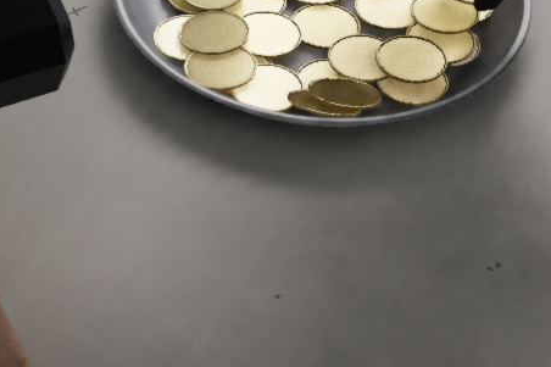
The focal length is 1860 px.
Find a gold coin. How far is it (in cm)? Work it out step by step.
Pixel: (205, 40)
Opposite edges: (178, 32), (249, 32)
Size in pixels = 249 - 178 = 71 px
Actual size ≈ 3.3 cm
Distance from the camera = focal length * actual size / size in pixels = 1860 * 3.3 / 71 = 86.5 cm
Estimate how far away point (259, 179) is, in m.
0.807
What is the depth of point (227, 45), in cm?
86.0
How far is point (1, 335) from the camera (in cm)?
59.1
